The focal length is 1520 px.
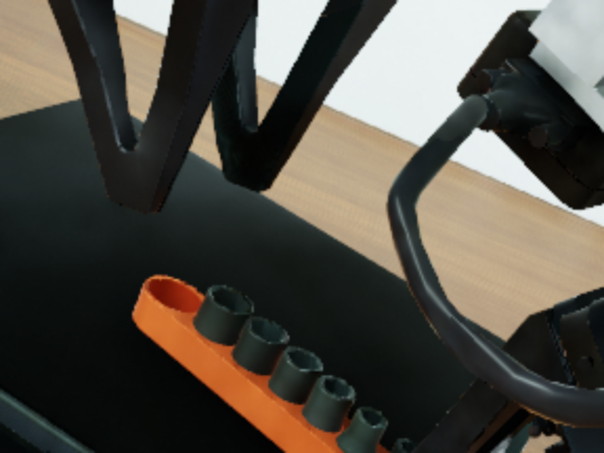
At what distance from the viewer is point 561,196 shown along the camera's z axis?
332mm

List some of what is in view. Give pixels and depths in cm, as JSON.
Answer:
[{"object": "orange socket strip", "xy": [166, 305], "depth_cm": 43.0}]

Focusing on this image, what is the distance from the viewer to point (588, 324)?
0.29 meters

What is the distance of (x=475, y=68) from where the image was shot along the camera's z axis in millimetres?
342

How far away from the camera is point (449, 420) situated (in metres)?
0.35

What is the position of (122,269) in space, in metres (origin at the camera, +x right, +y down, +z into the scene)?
(-0.054, 0.013, 0.462)

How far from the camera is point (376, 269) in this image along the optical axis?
1.737 ft

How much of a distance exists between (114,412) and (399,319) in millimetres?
135

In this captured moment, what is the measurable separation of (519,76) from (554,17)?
0.56 inches

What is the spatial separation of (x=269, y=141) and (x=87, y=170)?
0.386ft

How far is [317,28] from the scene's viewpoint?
0.40 metres

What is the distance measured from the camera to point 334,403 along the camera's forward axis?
38.6cm

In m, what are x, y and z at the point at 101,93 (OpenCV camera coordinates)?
(-0.049, -0.033, 0.377)

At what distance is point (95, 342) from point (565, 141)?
0.16 metres

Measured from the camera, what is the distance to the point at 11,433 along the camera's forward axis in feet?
1.25
